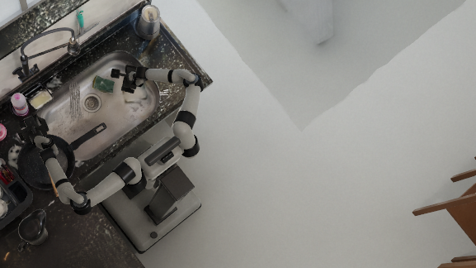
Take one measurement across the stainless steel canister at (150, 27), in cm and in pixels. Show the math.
Physical span: about 11.1 cm
Endpoints: (137, 25), (159, 29)
Span in the image = sqrt((159 - 137)^2 + (29 - 25)^2) = 22 px
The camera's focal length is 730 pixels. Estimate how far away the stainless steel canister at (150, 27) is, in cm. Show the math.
Distance = focal length * physical span / span in the image = 730 * 11.1 / 22 = 368.3 cm
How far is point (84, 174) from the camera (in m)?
3.573
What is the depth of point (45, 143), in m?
3.224
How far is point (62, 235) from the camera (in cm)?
351.2
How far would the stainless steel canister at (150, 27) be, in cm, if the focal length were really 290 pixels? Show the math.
Distance = focal length * physical span / span in the image = 290 * 11.1 / 22 = 146.3 cm
